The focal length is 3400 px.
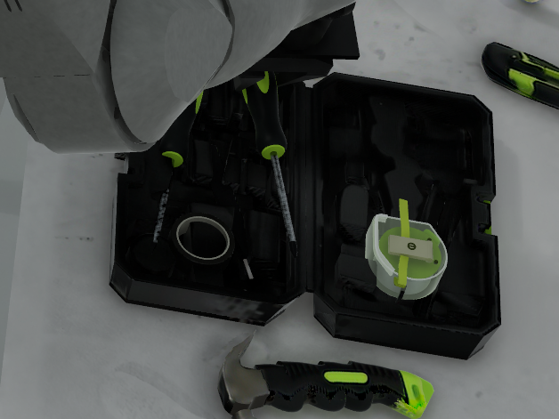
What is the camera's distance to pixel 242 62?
2.235 meters

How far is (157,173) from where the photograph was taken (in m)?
2.647

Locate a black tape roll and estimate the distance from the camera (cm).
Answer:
(182, 264), 260.3 cm

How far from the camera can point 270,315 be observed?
2.601m

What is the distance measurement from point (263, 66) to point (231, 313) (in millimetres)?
191

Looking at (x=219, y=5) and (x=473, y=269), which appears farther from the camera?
(x=473, y=269)

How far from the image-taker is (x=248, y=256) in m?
2.626

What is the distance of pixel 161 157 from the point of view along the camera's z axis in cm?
265.9

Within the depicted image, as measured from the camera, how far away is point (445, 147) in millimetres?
2775

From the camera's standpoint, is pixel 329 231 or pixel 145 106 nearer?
pixel 145 106

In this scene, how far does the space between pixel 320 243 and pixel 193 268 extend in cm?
10.8

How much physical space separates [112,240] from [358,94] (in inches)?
10.67

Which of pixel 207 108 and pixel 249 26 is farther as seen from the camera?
pixel 207 108

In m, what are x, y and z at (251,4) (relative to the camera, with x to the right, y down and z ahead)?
(-0.018, -0.134, 2.219)

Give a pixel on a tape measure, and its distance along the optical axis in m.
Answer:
[405,241], 2.649 m

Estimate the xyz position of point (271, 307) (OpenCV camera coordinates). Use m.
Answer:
(-0.006, 0.075, 2.592)

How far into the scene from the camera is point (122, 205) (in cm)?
261.1

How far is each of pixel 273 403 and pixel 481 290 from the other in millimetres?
210

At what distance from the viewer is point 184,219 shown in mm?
2619
